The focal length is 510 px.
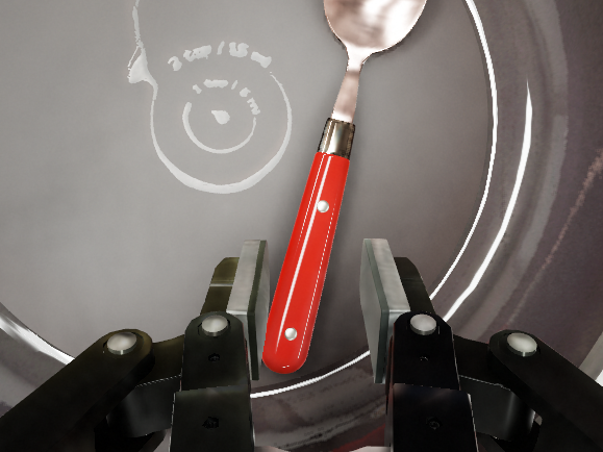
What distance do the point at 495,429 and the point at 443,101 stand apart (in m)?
0.147

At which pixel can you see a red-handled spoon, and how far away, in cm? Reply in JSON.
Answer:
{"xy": [385, 3], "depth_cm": 21.0}

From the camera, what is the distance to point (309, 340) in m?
0.199

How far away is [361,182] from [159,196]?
0.081 meters

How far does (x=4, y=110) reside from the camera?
0.198 meters

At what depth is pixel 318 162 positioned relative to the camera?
199mm

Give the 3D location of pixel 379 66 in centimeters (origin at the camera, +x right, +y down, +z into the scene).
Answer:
(3.2, -6.6, 21.3)

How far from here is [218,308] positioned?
0.400ft

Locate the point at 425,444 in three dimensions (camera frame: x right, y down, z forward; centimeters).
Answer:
(1.8, 3.2, 7.5)

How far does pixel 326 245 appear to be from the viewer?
0.199 m

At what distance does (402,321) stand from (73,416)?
65 mm

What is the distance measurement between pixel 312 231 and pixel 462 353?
98mm

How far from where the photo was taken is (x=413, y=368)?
0.096 meters

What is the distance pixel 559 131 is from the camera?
0.675 feet

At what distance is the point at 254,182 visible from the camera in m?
0.206
